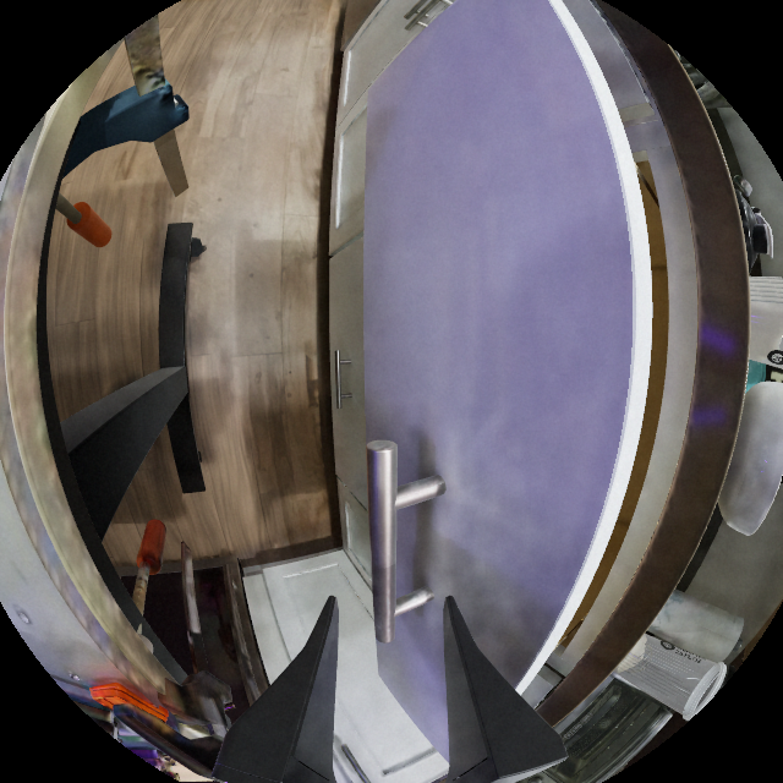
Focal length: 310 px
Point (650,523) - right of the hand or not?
yes
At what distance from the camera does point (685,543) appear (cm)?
13.0
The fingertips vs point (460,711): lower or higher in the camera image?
higher
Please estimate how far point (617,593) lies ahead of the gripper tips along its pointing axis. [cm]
6.9
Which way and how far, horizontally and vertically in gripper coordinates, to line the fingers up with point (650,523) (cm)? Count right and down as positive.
(22.3, 4.0)
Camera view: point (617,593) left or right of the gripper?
right
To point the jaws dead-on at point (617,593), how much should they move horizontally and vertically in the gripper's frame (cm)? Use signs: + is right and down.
(22.3, 12.9)
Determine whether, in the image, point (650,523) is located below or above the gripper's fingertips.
above
